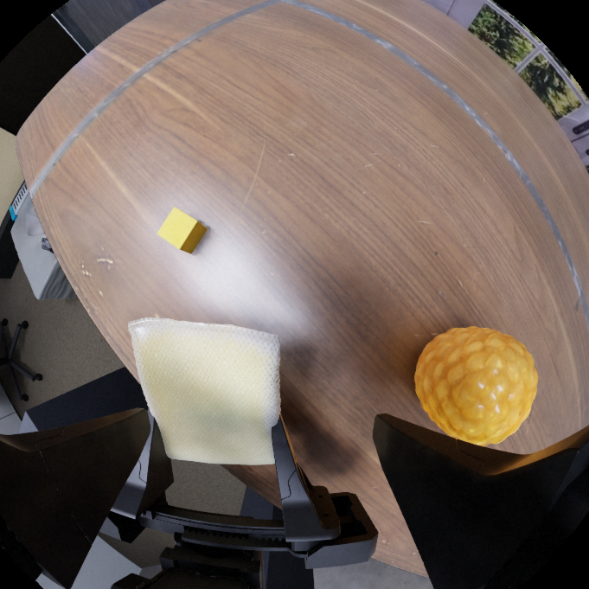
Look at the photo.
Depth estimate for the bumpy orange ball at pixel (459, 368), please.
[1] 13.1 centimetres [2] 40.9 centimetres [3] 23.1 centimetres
1
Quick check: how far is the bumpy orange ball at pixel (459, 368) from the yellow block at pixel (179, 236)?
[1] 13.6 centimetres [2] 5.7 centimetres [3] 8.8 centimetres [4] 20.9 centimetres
4
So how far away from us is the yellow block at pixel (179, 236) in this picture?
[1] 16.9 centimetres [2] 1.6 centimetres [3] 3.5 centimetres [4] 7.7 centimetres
1
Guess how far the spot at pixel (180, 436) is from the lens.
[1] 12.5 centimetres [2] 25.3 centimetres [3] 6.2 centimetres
1
